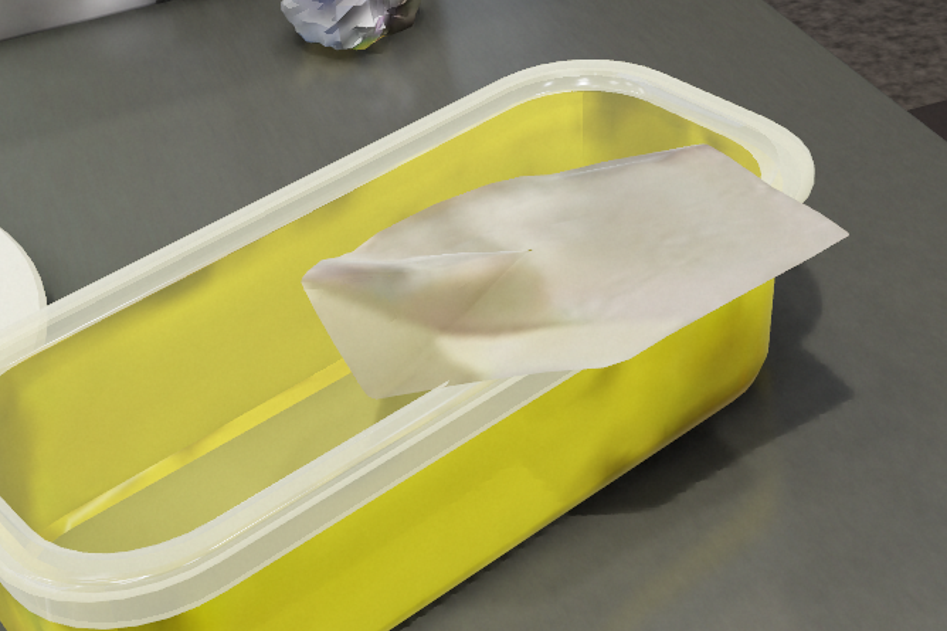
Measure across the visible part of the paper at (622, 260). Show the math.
Physical size ≈ 12.9 cm
Edge pixels: (317, 315), (834, 222)
Size in the image = √((834 - 317)² + (315 - 222)²) = 525 px
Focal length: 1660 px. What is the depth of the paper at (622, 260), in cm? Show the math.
Distance from the camera = focal length · physical size / size in the image = 1660 · 12.9 / 525 = 40.8 cm
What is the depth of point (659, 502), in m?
0.438
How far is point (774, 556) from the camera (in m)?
0.419
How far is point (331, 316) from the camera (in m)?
0.387
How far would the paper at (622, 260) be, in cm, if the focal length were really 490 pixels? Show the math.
Distance from the camera = focal length · physical size / size in the image = 490 · 12.9 / 525 = 12.0 cm
